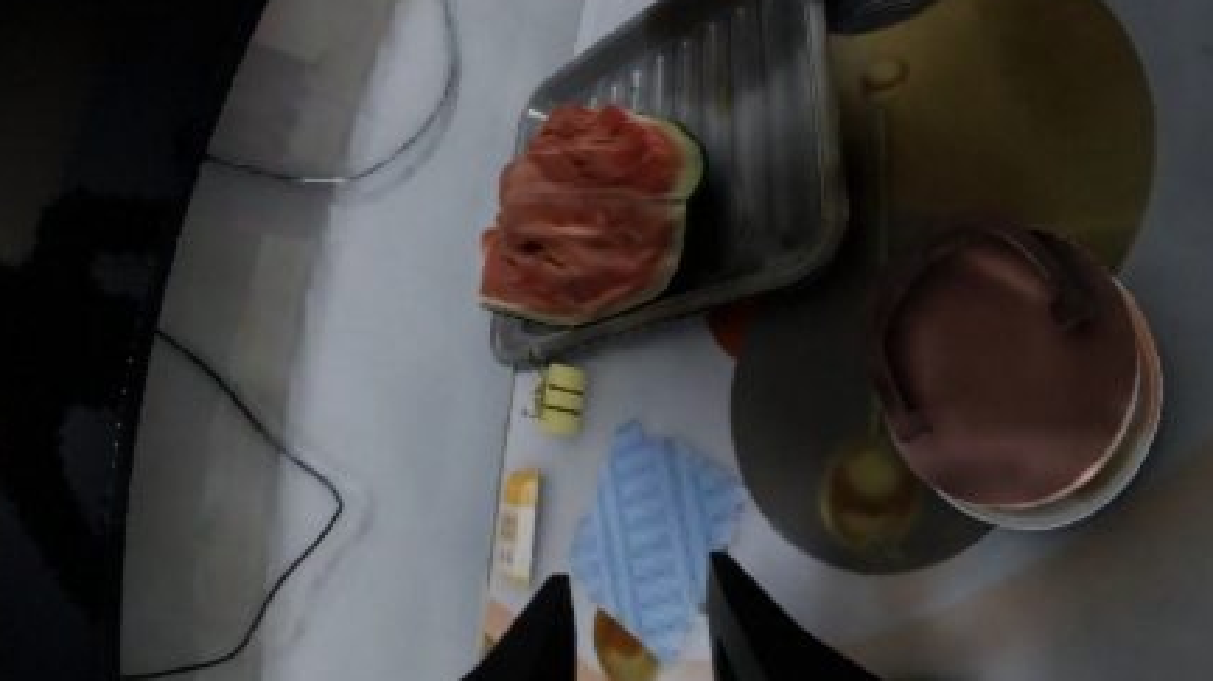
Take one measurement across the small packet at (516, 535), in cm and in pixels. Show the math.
True span ≈ 9.2 cm
Opposite edges: (512, 582), (522, 471)
Apparent span = sqrt((522 - 512)^2 + (582 - 471)^2) = 111 px
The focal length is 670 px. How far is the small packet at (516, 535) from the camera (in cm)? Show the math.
Depth = focal length * true span / apparent span = 670 * 9.2 / 111 = 55.5 cm
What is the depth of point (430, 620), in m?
0.669
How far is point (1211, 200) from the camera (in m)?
0.213
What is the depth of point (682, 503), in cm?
41.5
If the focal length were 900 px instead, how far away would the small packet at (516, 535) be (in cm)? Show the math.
Depth = focal length * true span / apparent span = 900 * 9.2 / 111 = 74.6 cm
